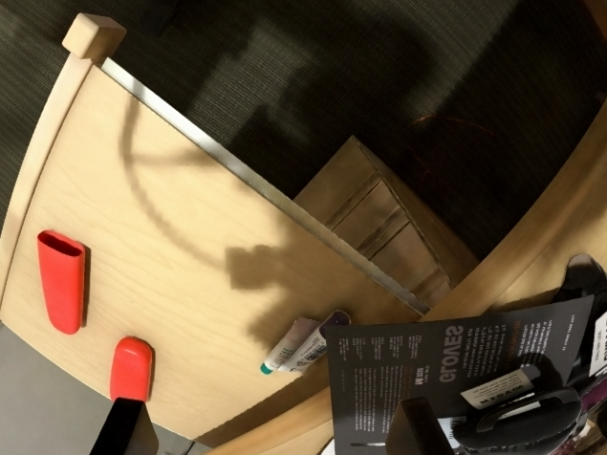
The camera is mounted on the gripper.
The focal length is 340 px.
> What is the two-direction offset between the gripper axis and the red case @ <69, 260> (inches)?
left 5.9 inches / down 0.9 inches
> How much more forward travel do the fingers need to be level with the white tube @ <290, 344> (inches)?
approx. 6.0 inches
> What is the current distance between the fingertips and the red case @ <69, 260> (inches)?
approx. 8.1 inches
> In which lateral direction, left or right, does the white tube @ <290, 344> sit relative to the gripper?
right
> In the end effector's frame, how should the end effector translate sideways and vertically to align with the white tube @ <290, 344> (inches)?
right 0.6 inches / down 3.8 inches
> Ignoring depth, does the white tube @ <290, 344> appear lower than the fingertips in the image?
no
